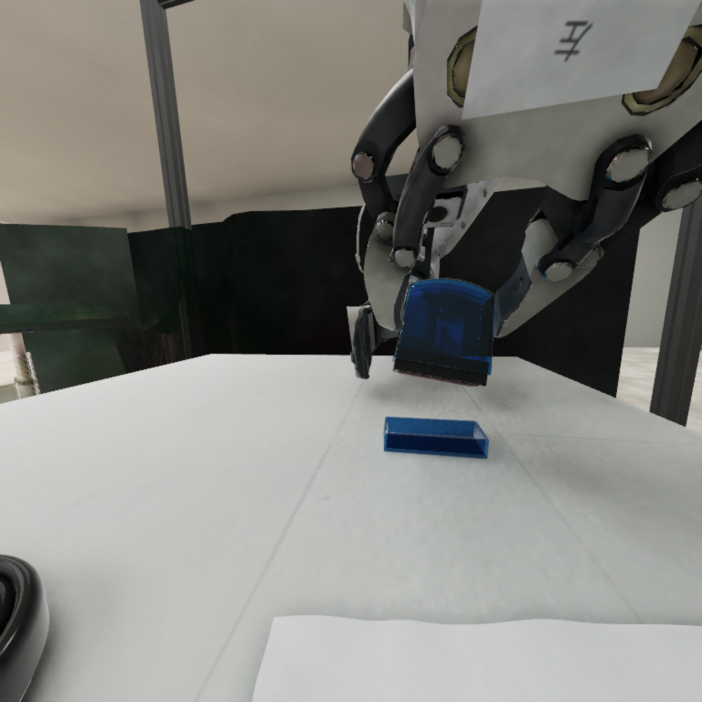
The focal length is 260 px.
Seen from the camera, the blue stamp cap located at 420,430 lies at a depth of 14 cm.
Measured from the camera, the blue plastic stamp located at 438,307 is 14 cm away.
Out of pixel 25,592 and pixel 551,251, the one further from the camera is pixel 551,251.
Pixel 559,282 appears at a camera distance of 10 cm.
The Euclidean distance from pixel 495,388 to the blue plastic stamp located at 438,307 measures 13 cm.
